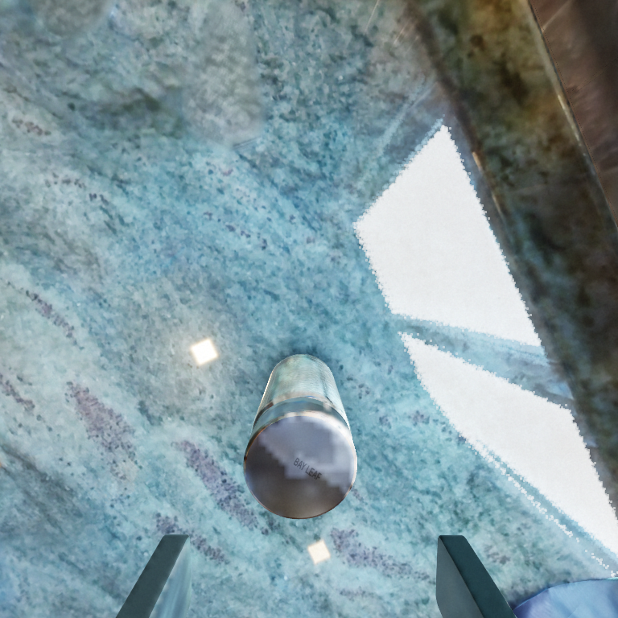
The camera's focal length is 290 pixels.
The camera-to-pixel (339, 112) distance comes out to 7.4 in.
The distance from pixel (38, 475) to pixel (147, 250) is 6.9 in.
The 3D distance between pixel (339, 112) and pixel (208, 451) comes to 9.7 in.
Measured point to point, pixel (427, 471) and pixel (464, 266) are 5.8 in apart.
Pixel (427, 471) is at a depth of 8.2 in.
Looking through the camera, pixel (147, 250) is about 7.6 in away.
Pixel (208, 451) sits 8.0 in from the camera.
